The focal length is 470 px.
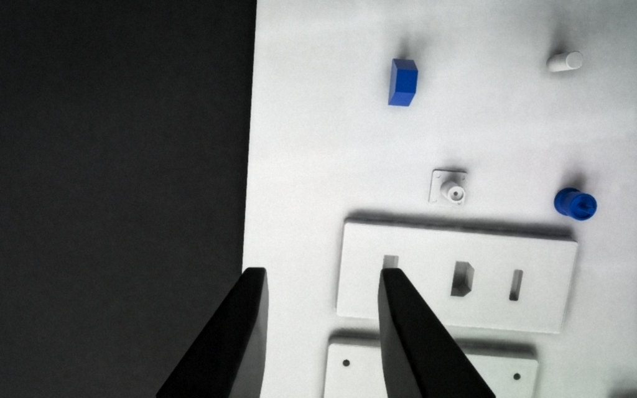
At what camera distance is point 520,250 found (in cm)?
23.4

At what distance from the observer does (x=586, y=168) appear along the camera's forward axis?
0.23 m

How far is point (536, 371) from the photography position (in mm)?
247

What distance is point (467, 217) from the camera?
0.24 metres

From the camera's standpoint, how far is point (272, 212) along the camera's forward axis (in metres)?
0.24

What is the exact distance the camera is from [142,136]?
238 millimetres

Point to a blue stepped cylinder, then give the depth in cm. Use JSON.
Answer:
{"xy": [582, 203], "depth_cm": 22.3}

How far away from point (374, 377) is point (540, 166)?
13.8cm

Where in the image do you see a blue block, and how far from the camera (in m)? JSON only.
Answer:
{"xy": [403, 76], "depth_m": 0.200}

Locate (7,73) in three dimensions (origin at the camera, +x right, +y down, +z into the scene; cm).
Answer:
(-15.4, -6.2, 23.3)

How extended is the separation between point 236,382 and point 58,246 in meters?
0.22

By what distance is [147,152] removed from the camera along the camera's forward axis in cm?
24.0

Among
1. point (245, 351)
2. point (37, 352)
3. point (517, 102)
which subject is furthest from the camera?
point (37, 352)

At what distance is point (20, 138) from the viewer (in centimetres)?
23.9

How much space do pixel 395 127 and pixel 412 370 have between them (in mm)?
170

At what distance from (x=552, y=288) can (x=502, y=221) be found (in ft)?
0.14

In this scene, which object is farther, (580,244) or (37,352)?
(37,352)

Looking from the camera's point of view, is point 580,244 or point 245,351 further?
point 580,244

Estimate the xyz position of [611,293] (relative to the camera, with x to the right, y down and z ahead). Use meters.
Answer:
(0.154, 0.049, 0.247)
